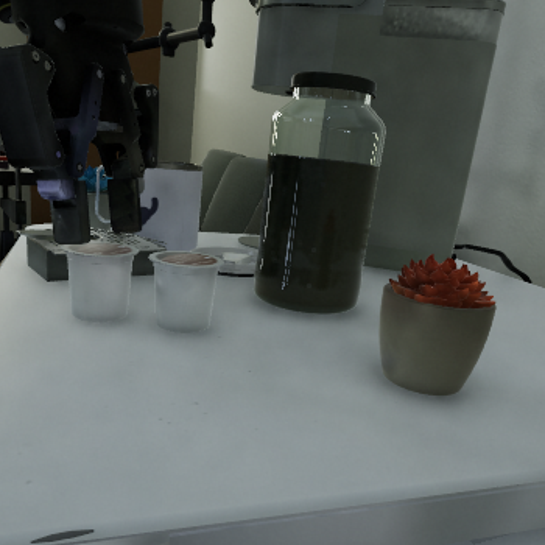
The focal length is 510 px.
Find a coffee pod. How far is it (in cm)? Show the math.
Pixel: (105, 282)
Edge pixels: (99, 241), (99, 321)
Apparent size = 321 − 241 = 80 px
Actual size ≈ 5.6 cm
Depth = focal length × actual size ÷ apparent size = 510 × 5.6 ÷ 80 = 35.7 cm
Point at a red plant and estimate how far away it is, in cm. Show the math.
Pixel: (455, 318)
Edge pixels: (416, 392), (449, 258)
Apparent size = √((449 − 416)² + (392 − 258)²) = 138 px
Actual size ≈ 7.6 cm
Depth = focal length × actual size ÷ apparent size = 510 × 7.6 ÷ 138 = 28.1 cm
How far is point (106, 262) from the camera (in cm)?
32.6
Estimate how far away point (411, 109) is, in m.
0.561
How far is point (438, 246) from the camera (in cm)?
59.0
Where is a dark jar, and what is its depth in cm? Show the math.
Pixel: (313, 198)
Edge pixels: (305, 312), (333, 88)
Apparent size = √((333 − 305)² + (312 − 88)²) = 226 px
Actual size ≈ 16.7 cm
Depth = focal length × actual size ÷ apparent size = 510 × 16.7 ÷ 226 = 37.7 cm
